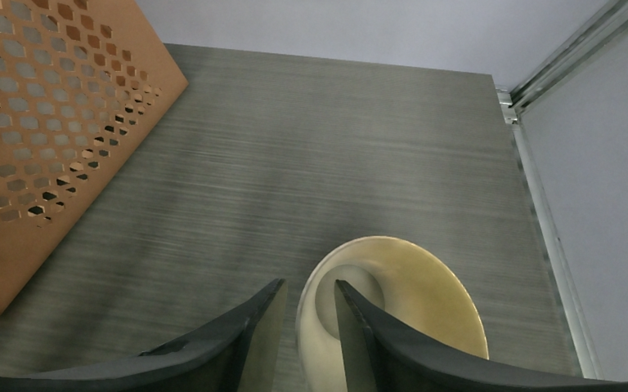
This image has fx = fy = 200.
- How far does the light orange organizer at (115, 22) lie from the point of view of this shot?
- Approx. 18.8cm.
- How distant is the light orange organizer at (115, 22) from pixel (39, 41)?
- Approx. 6.5cm.
- How far is pixel (40, 289) from where the picture was taken?
- Approx. 18.3cm.
- I want to know how far pixel (39, 41) is from the camera.
- Approx. 17.8cm.
